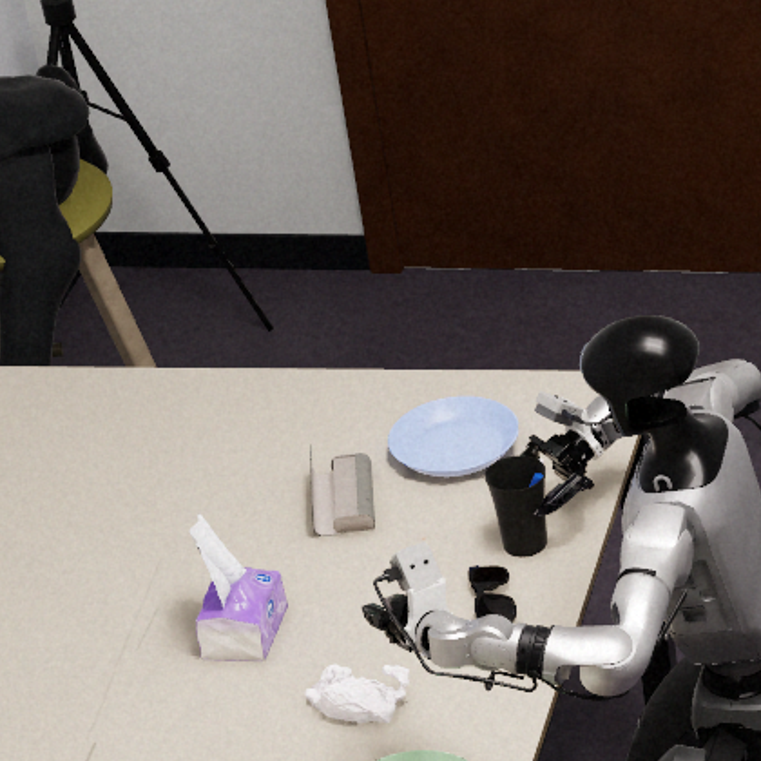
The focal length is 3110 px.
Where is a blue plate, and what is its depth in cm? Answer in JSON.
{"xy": [432, 443], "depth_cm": 444.0}
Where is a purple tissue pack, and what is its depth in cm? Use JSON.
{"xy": [225, 616], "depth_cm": 404.1}
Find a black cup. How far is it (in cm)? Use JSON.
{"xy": [529, 539], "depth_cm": 416.9}
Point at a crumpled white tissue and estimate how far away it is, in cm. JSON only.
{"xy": [354, 693], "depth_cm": 391.8}
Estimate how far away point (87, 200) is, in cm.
535.8
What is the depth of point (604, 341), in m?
3.731
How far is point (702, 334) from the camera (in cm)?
605.4
